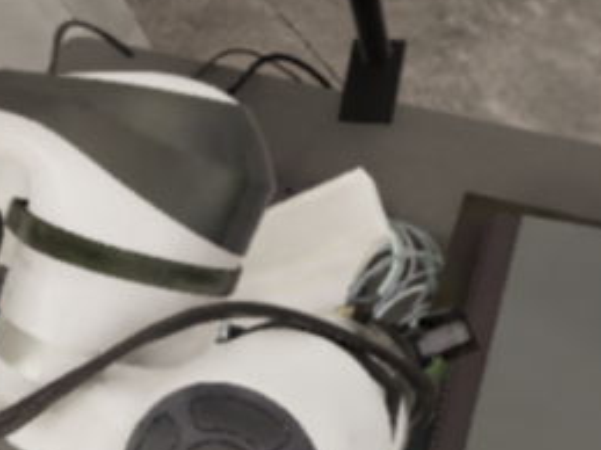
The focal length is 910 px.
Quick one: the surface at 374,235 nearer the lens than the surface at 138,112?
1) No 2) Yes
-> 1
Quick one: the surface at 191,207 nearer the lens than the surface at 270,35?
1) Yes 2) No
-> 1
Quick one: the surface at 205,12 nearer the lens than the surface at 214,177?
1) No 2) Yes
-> 1
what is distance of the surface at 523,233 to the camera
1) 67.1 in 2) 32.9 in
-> 2
